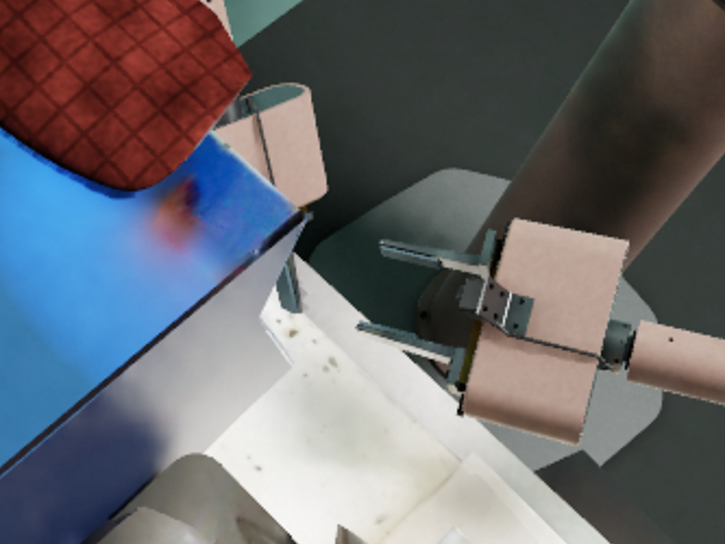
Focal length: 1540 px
Can you measure point (504, 16) to point (665, 122)?
[1] 0.2m [2] 0.5m [3] 1.9m [4] 0.9m
[4] 0.9m
What's the camera depth reading for point (429, 51)?
[1] 3.8m [2] 1.5m [3] 6.1m [4] 2.4m
[4] 2.4m
How far is point (458, 225) from me, looking through this camera?
[1] 4.7m [2] 2.2m
[2] 2.2m
nearer the camera? point (665, 122) or point (44, 477)
[1] point (44, 477) [2] point (665, 122)
[1] point (44, 477)
Depth to point (210, 192), please.
[1] 1.3m [2] 0.7m
[2] 0.7m
which of point (606, 212) and point (504, 16) does the camera see from farther away
[1] point (504, 16) [2] point (606, 212)
[1] point (504, 16)
